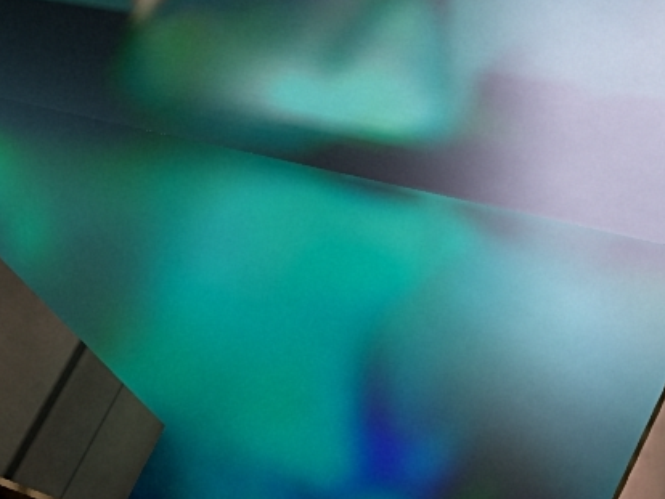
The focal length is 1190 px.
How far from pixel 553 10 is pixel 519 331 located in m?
0.19

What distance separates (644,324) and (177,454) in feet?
0.70

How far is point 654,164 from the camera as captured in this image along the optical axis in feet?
1.80

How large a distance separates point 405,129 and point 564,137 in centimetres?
8.1

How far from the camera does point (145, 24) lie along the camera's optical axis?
2.312 ft

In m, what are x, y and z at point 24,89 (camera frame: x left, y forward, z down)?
(0.183, 0.706, -0.095)

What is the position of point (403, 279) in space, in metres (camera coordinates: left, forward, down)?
(-0.033, 0.556, 0.014)

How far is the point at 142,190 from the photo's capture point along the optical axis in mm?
634

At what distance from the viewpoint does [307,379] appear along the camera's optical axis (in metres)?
0.54

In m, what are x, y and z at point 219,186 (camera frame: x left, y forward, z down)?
(0.059, 0.620, -0.033)

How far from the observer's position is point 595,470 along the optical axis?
48.0 centimetres

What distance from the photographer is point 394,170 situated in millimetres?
592

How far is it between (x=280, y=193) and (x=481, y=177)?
0.10 m

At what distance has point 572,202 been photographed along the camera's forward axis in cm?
55.1

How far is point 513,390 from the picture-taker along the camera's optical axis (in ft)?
1.67

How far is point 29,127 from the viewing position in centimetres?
68.6

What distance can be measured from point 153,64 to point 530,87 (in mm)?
223

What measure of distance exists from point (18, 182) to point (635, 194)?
337 mm
